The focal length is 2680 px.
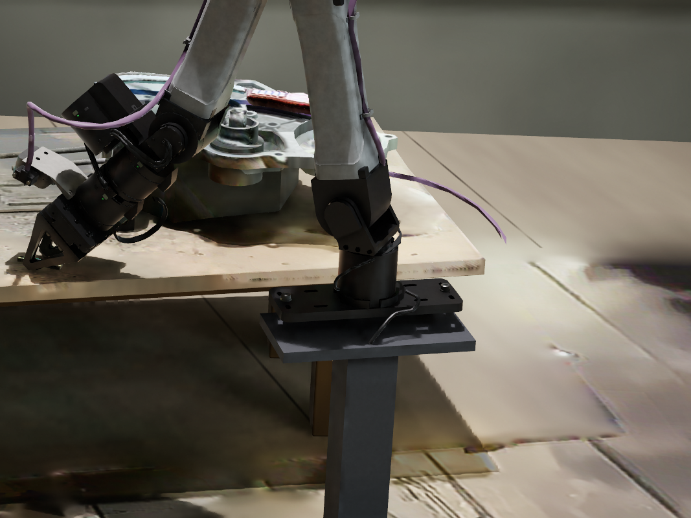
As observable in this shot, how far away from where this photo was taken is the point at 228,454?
3149 millimetres

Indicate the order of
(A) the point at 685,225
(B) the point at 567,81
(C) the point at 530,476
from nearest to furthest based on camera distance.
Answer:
(C) the point at 530,476 → (A) the point at 685,225 → (B) the point at 567,81

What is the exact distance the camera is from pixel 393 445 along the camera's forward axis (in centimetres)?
320.1

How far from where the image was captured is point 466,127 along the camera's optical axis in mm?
4253

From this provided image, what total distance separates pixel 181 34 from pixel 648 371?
3.525 ft

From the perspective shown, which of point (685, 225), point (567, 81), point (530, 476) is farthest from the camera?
point (567, 81)

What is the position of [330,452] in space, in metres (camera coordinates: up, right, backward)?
(-0.211, -0.016, -2.907)

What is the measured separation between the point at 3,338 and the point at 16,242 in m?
0.41

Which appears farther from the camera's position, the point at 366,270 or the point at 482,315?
the point at 482,315

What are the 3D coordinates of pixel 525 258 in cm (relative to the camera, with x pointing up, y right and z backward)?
(0.1, 25.5, -378.5)

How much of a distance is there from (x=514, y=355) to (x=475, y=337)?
0.226ft

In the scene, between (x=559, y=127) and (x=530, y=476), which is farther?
(x=559, y=127)

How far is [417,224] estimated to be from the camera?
3.14 meters

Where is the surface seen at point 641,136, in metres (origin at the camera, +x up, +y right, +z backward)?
(0.196, 0.474, -4.283)

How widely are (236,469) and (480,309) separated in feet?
1.98

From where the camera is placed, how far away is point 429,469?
3.15 metres

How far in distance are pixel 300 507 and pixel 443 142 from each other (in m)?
1.28

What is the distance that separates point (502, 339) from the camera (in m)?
3.52

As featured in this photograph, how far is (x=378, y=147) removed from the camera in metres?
2.77

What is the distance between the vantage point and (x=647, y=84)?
4.25 metres

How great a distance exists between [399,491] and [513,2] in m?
1.29

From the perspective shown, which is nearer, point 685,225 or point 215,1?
point 215,1

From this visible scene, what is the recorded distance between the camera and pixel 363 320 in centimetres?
285.9
